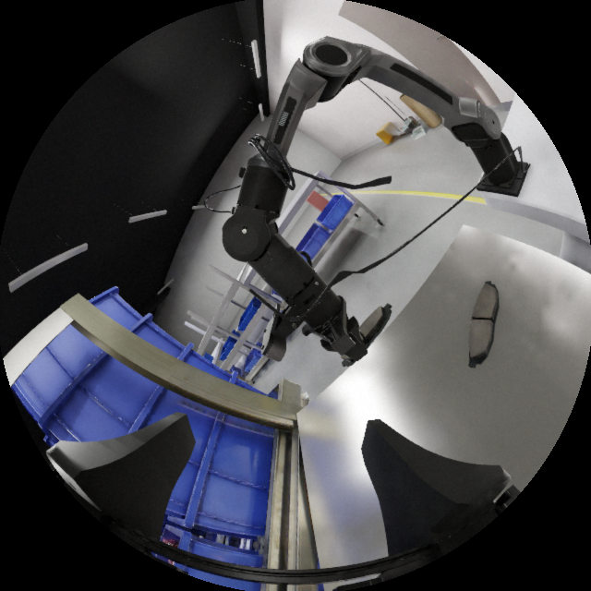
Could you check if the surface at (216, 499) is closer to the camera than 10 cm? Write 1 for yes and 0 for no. 0
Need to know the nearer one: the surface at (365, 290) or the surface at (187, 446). The surface at (187, 446)
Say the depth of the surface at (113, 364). 34.0 cm
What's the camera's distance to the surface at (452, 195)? 125.0 cm
